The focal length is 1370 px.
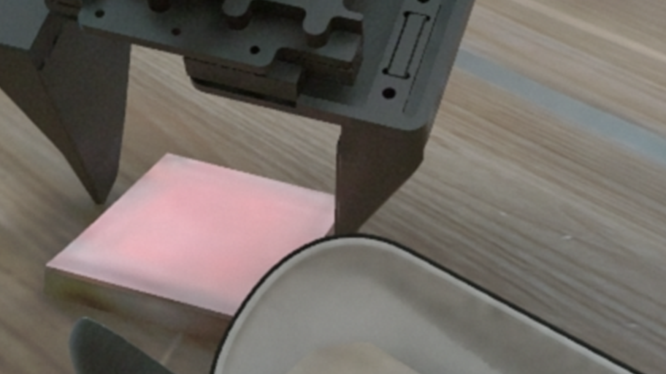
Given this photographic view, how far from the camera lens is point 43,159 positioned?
1.431 feet

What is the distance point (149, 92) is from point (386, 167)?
0.183 metres

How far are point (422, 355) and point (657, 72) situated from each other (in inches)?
13.32

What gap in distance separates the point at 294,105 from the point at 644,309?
0.137m

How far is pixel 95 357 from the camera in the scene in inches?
9.81

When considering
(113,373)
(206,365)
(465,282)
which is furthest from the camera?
(206,365)

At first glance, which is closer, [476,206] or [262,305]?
[262,305]

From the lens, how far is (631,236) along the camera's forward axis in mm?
449

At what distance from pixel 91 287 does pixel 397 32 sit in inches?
4.08

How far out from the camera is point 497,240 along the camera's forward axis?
43.2 centimetres

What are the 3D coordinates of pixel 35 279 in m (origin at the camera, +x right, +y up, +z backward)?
(-0.080, -0.025, -0.368)

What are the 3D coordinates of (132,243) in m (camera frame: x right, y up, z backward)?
(-0.055, -0.016, -0.377)

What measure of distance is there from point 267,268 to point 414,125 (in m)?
0.075

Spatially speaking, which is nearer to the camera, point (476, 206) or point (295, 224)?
point (295, 224)

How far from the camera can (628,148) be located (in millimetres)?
519

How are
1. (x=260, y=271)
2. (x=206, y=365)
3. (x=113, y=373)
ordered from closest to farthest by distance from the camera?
(x=113, y=373) → (x=206, y=365) → (x=260, y=271)

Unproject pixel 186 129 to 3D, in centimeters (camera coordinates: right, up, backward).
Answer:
(-5.1, 2.0, -47.5)

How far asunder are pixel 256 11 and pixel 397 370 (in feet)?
0.301

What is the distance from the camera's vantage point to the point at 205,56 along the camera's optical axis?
12.68 inches

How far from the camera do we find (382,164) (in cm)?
33.8

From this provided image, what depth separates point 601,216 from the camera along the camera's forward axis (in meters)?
0.460

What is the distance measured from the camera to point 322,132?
0.490 meters
